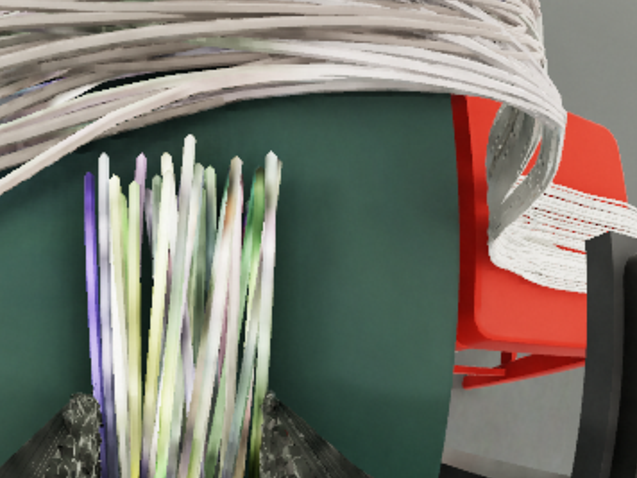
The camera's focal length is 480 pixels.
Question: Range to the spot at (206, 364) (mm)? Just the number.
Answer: 85

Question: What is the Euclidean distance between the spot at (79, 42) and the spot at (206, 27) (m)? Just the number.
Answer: 0.030

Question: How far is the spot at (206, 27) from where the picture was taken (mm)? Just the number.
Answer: 102

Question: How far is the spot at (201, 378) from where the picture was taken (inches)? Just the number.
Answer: 3.4

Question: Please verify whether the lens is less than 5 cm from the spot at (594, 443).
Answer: no

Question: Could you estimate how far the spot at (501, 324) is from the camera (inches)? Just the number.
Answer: 18.4

